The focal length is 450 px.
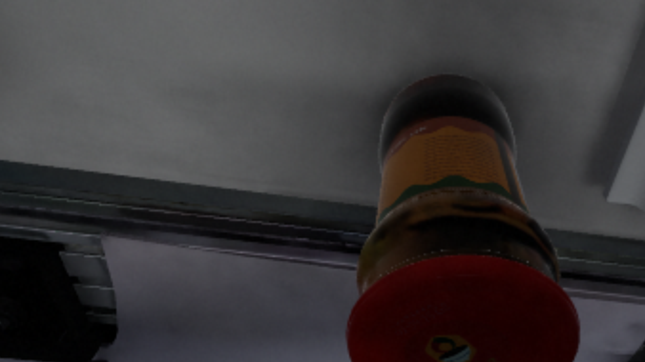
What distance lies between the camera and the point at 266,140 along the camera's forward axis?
258mm

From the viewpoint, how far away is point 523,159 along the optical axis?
23.0 cm

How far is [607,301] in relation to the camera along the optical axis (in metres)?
0.27

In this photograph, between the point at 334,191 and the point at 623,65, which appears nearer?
the point at 623,65

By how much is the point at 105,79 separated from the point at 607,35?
24.5 centimetres

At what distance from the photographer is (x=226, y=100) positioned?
0.819 feet

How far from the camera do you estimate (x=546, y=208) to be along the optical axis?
24.3 centimetres

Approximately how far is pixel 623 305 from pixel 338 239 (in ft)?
0.66

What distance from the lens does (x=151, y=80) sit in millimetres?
253

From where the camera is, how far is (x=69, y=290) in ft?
1.14

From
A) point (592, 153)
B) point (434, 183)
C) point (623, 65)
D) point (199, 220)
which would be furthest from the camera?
point (199, 220)

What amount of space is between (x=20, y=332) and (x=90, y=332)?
4.2 cm

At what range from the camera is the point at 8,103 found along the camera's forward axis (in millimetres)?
278

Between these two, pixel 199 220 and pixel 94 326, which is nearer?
pixel 199 220

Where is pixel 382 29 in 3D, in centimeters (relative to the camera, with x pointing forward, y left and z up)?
(21.2, -3.2, 7.0)

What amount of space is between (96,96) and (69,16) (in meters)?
0.04

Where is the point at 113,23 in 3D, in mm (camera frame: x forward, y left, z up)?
(240, 89, 71)
